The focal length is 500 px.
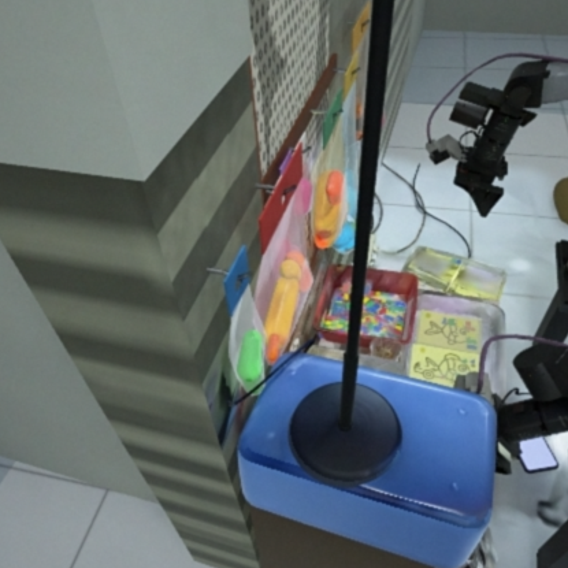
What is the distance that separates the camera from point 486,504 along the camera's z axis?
1.451ft

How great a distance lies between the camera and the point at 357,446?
47.3 centimetres

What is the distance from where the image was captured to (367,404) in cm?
50.8

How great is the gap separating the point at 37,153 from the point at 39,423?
0.762m

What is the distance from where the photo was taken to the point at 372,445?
0.474 meters

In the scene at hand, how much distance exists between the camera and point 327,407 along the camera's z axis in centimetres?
50.6

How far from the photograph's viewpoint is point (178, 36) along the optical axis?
32.9 centimetres

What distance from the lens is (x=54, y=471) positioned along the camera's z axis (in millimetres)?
1118

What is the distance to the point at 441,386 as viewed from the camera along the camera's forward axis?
54.5 centimetres

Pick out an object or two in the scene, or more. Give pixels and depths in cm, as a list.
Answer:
- blue plastic bin (408, 519): 45.3 cm
- pale yellow pack (467, 327): 100.5 cm
- packaged green toy (241, 346): 47.1 cm
- packaged orange-yellow toy (289, 259): 56.0 cm

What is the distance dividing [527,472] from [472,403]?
702 mm

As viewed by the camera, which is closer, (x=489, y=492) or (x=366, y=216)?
(x=366, y=216)

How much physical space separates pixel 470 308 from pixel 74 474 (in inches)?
36.82

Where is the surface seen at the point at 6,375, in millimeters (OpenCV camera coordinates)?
(-461, 153, 813)

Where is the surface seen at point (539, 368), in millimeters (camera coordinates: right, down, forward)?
(342, 115, 672)

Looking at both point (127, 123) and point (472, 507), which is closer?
point (127, 123)

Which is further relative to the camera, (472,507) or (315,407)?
(315,407)

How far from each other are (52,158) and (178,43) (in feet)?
0.352
